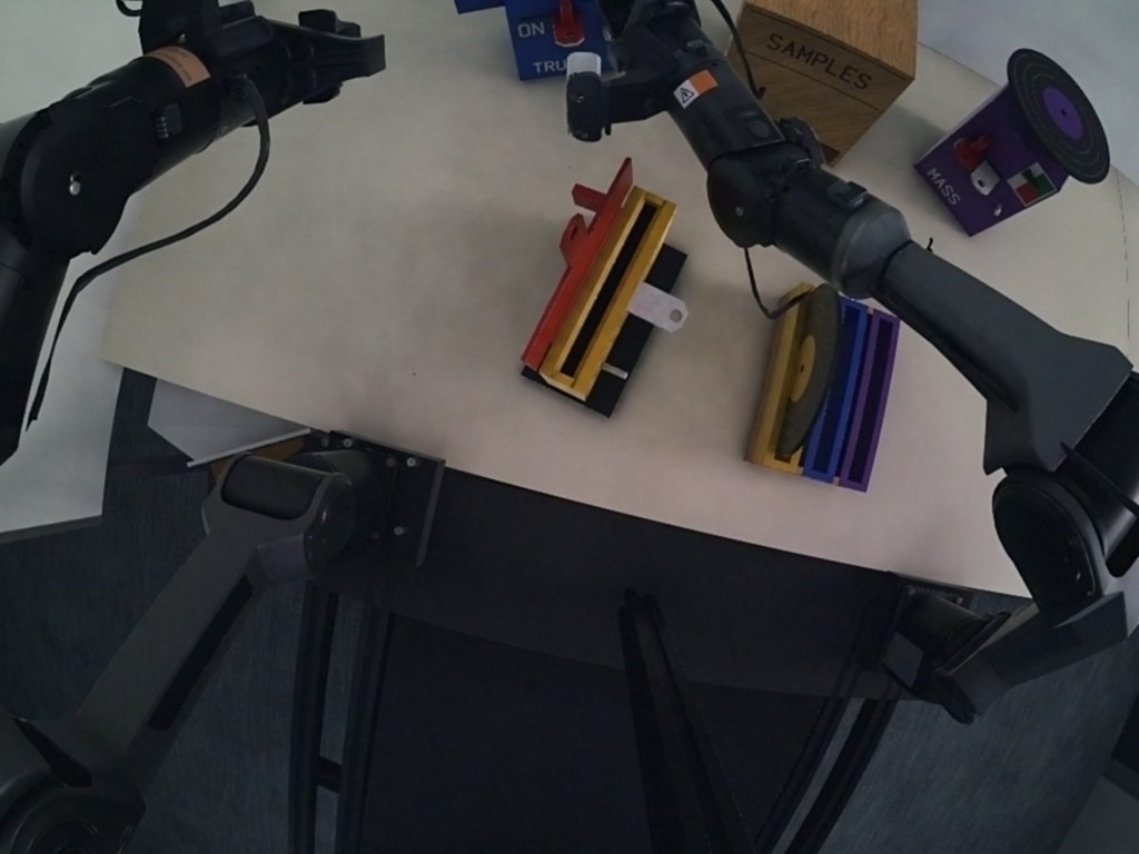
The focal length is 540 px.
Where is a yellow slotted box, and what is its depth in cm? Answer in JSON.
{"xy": [616, 321], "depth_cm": 39.3}
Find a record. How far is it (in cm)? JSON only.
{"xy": [802, 408], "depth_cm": 39.3}
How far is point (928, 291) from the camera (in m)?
0.203
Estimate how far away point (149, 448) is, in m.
1.302
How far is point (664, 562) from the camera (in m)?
0.505
